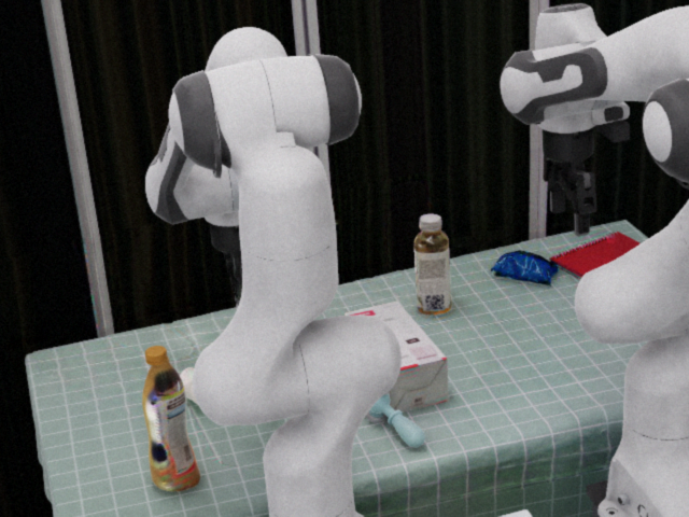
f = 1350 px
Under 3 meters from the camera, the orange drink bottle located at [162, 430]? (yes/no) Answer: yes
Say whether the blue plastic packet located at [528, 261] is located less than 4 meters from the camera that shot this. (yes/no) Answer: yes
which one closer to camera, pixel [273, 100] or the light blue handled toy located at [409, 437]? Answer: Pixel [273, 100] is closer to the camera.
